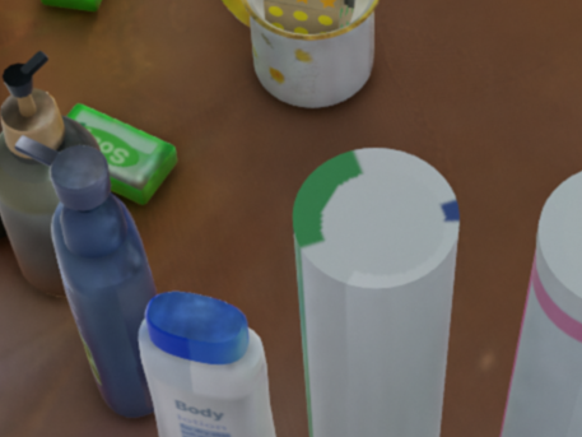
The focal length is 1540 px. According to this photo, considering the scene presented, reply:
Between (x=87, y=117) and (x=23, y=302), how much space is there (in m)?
0.145

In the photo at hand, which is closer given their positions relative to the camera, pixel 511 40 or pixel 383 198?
pixel 383 198

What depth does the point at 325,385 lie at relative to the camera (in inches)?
26.78

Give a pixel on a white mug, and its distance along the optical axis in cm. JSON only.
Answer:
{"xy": [293, 73], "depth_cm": 108.3}

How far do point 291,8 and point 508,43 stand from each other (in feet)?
0.615

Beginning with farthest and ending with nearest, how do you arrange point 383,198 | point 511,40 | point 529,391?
point 511,40 → point 529,391 → point 383,198

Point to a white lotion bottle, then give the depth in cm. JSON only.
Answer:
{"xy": [208, 403], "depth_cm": 83.8}

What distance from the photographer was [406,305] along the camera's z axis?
1.990 feet

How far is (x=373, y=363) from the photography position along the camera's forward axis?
0.644m

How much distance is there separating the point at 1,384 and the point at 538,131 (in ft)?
1.360

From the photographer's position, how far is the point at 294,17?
1.058 meters

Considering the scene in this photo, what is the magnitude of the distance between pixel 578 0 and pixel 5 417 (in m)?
0.526

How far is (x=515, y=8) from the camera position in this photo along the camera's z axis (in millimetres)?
1163

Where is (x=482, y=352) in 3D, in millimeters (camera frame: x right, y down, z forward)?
(125, 88, 1007)

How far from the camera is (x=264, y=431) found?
2.889 ft

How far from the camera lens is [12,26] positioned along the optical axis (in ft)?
3.839

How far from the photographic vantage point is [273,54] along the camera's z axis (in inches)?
42.41

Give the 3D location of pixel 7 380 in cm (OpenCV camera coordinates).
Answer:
(-18.6, 10.6, 100.8)
